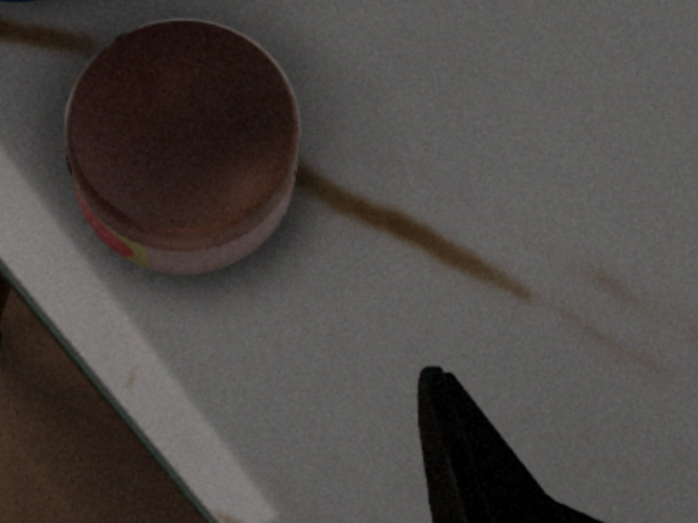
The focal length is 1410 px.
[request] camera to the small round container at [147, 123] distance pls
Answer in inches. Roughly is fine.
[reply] 11in.
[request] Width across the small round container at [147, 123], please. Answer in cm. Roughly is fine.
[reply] 4cm.
